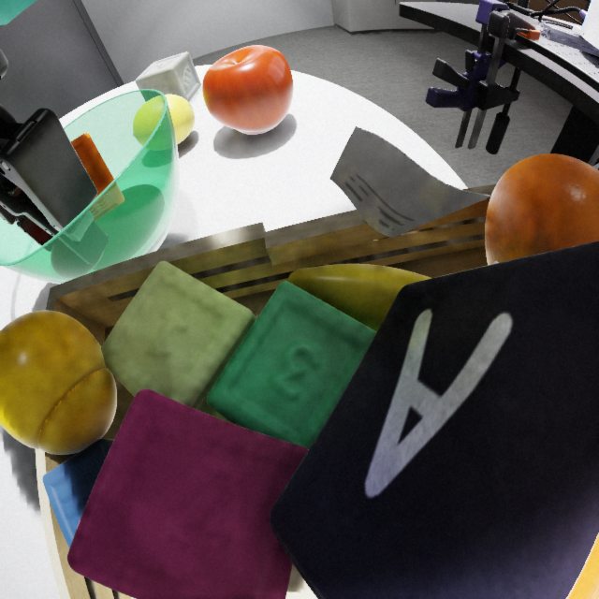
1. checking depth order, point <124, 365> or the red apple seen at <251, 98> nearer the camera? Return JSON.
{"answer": "point <124, 365>"}
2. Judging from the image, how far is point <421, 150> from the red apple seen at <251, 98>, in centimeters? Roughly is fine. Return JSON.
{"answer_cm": 14}
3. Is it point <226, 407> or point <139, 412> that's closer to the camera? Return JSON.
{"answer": "point <139, 412>"}
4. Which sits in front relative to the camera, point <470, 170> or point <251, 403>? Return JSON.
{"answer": "point <251, 403>"}
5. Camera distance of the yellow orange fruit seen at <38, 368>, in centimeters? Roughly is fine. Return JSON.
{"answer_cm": 8}
